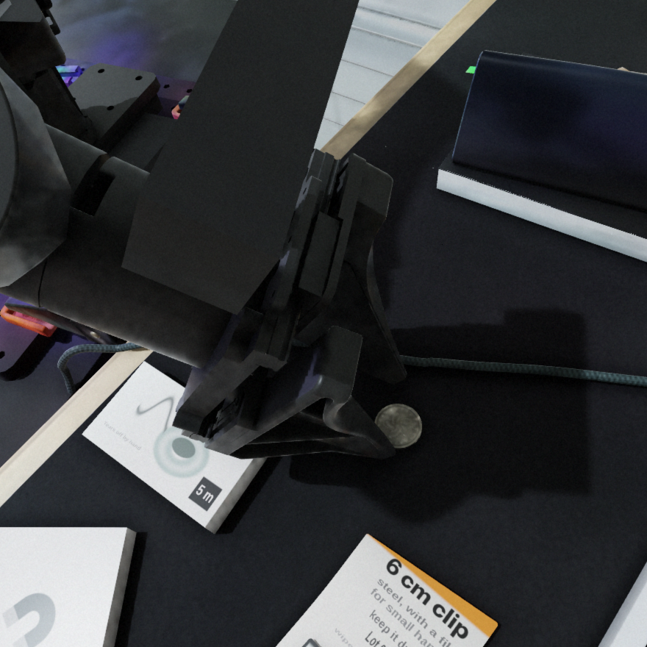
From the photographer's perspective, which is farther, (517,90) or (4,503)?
(517,90)

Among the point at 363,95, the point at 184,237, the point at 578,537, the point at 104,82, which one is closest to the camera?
the point at 184,237

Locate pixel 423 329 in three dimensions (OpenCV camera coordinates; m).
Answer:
(0.057, 0.004, 0.301)

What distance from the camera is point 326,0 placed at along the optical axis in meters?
0.128

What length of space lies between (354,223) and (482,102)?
18.4 centimetres

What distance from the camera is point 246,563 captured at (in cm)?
24.5

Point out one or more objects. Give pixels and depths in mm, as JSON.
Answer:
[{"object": "black rectangular slab", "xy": [571, 133], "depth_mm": 304}, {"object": "braided cord", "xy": [625, 379], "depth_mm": 266}]

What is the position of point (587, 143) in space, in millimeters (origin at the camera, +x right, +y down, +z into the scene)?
(148, -100, 302)

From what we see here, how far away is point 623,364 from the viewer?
277mm

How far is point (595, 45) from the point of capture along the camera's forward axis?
1.379 ft

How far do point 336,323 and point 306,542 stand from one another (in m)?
0.104

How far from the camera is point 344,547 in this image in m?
0.244

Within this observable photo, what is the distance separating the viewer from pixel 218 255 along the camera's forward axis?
0.315ft

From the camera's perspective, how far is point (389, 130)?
39.5 centimetres

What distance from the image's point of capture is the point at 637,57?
40.6 cm

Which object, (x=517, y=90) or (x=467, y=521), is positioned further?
(x=517, y=90)

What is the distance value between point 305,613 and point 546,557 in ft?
0.353

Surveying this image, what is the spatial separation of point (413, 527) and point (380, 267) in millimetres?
153
